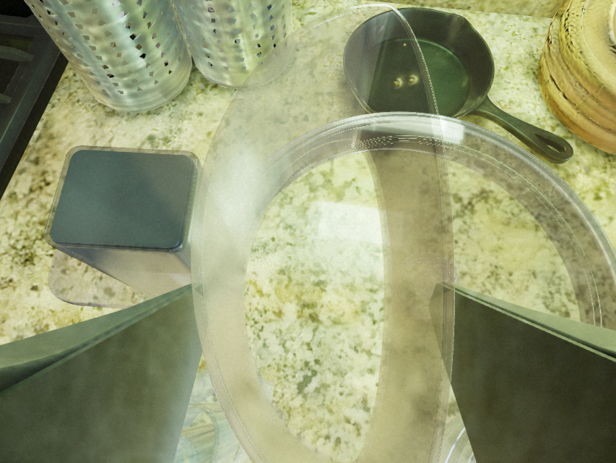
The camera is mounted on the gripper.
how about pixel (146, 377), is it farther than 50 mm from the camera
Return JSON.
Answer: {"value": true}
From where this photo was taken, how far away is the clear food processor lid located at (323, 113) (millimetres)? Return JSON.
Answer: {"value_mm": 177}
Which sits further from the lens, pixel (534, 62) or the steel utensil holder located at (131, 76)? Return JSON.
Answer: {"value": "pixel (534, 62)"}
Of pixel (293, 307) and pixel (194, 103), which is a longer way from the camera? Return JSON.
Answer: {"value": "pixel (194, 103)"}
